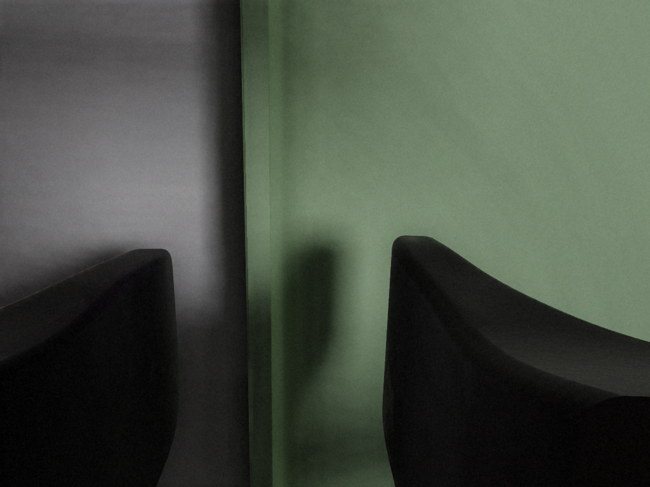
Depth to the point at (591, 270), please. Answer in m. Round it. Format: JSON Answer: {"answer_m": 0.14}
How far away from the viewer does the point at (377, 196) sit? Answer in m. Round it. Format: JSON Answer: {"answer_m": 0.12}
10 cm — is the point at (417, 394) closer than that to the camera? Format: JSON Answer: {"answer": true}
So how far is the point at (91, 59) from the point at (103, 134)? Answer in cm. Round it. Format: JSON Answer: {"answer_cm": 1}
